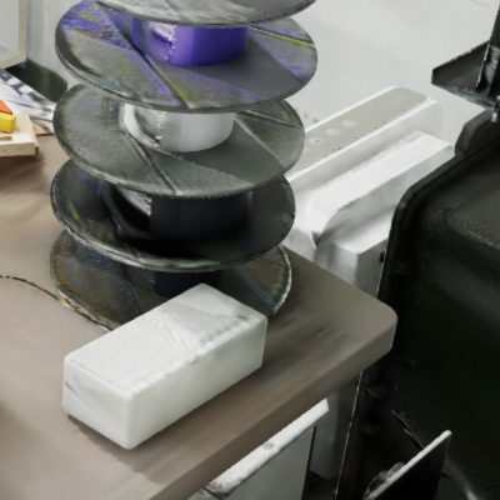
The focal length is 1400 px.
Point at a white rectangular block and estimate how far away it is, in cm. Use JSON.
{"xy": [211, 336], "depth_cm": 103.6}
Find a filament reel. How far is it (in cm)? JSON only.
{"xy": [158, 51], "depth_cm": 105.5}
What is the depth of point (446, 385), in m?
1.659
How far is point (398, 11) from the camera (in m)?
2.271
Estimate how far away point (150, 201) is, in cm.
108.6
